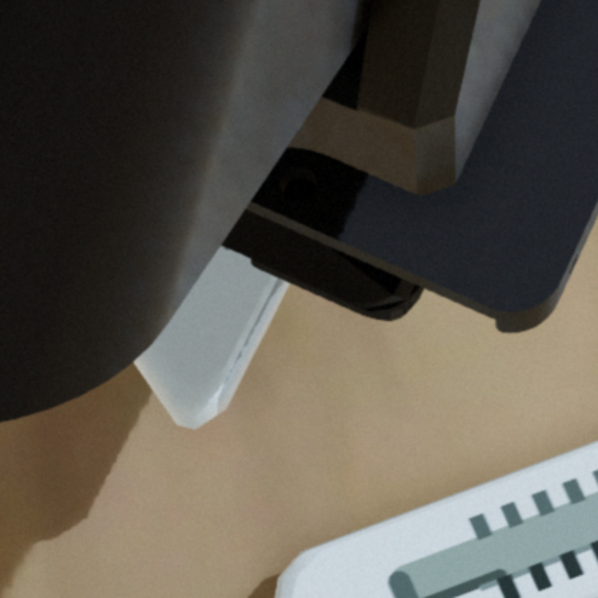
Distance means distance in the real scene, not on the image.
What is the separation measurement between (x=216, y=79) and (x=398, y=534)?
23.0cm

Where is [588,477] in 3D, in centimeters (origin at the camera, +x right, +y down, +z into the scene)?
(4.1, 2.5, 48.2)

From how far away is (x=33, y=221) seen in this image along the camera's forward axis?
0.249m

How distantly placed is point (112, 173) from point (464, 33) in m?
0.069

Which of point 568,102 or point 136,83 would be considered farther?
point 568,102

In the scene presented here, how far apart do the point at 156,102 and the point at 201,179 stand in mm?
17

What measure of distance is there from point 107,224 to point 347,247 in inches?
4.87

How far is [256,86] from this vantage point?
0.879 ft

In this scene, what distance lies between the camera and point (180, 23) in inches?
9.56

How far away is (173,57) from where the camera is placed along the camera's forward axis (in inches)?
9.65

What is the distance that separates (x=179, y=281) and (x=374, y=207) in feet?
0.341

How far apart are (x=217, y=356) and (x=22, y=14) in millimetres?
223

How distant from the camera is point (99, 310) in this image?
0.261m

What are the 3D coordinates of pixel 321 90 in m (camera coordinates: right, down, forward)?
(0.002, -0.019, 0.302)

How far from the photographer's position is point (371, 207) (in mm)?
375

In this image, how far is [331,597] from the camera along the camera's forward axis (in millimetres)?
473

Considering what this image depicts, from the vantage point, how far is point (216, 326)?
0.457 m

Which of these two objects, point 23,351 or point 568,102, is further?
point 568,102

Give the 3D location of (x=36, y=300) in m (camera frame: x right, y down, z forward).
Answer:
(-0.020, 0.000, 0.255)

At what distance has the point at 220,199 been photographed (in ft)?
0.901
